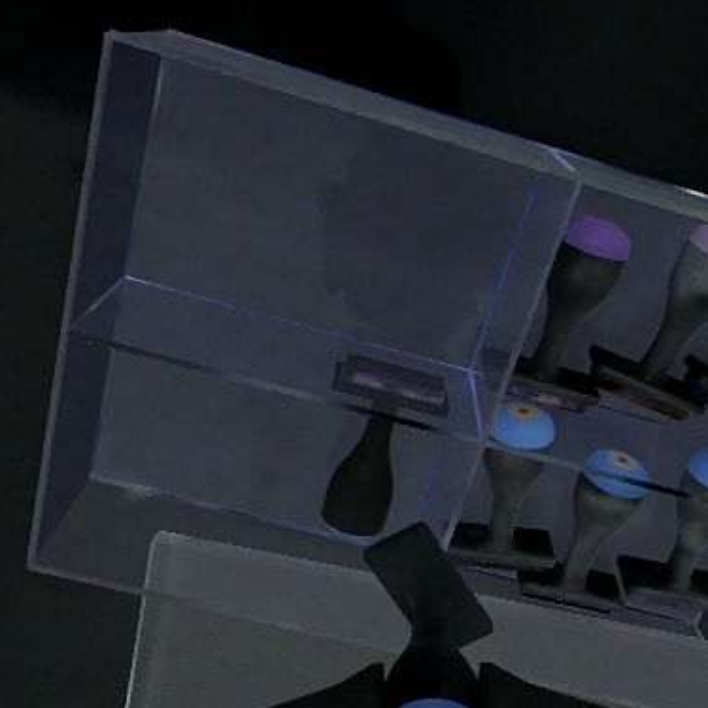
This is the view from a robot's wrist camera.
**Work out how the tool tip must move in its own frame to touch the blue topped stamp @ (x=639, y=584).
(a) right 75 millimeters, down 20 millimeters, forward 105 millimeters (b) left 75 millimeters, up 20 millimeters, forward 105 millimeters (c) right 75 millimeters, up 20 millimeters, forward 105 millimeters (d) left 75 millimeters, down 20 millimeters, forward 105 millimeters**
(a) right 75 millimeters, down 20 millimeters, forward 105 millimeters

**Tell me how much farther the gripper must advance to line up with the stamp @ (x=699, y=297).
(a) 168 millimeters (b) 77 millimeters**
(b) 77 millimeters

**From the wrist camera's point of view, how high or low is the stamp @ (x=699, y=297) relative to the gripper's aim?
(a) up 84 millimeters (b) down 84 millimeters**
(a) up 84 millimeters

